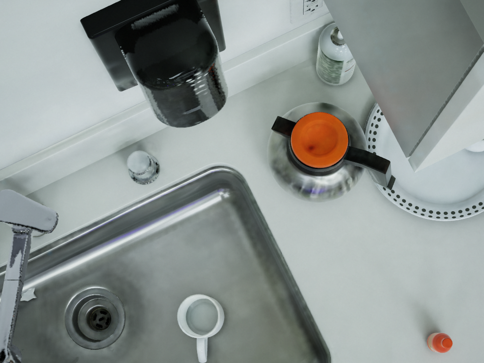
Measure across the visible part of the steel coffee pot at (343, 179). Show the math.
Real span ≈ 16.4 cm
Opposite edges: (268, 161), (366, 143)
Span in the image = √((366 − 268)² + (161 − 143)²) = 100 px
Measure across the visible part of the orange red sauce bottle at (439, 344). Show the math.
Real span ≈ 3.2 cm
Opposite edges: (439, 332), (439, 352)
Span in the image = 352 − 332 = 20 px
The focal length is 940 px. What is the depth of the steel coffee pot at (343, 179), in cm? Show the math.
Distance = focal length × real span ÷ span in the image = 940 × 16.4 ÷ 100 = 154.2 cm
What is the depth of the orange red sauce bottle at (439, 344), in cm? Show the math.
Distance = focal length × real span ÷ span in the image = 940 × 3.2 ÷ 20 = 150.4 cm
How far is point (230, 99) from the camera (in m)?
1.678
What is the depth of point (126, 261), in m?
1.780
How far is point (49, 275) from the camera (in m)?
1.774
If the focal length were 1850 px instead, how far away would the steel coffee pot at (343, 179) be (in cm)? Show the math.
Distance = focal length × real span ÷ span in the image = 1850 × 16.4 ÷ 100 = 303.4 cm
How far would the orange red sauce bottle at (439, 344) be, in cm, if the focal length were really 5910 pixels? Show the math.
Distance = focal length × real span ÷ span in the image = 5910 × 3.2 ÷ 20 = 945.6 cm
